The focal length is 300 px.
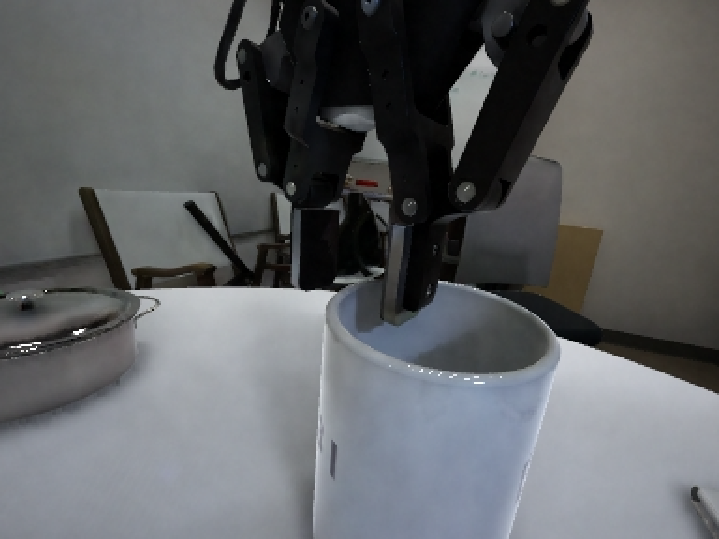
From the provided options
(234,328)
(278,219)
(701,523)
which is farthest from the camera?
(278,219)

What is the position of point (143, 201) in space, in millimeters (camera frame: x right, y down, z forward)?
(-673, -220, 1100)

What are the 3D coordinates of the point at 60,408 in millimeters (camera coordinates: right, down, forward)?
(-162, 78, 197)

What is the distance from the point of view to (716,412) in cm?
19.4

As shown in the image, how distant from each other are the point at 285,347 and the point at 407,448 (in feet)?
0.67

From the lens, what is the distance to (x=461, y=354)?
0.14 m

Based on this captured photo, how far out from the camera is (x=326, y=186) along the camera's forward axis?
139 millimetres

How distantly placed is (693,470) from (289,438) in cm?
23.4

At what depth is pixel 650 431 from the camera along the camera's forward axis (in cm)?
17.8

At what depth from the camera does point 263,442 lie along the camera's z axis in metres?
0.17

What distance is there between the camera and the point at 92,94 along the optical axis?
1031mm

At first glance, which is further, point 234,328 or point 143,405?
point 234,328

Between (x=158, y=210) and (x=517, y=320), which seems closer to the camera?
(x=517, y=320)

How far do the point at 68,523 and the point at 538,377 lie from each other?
18.4cm

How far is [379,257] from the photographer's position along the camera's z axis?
1697 millimetres

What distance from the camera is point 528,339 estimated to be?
109mm

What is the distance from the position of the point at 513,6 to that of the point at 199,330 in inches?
11.96
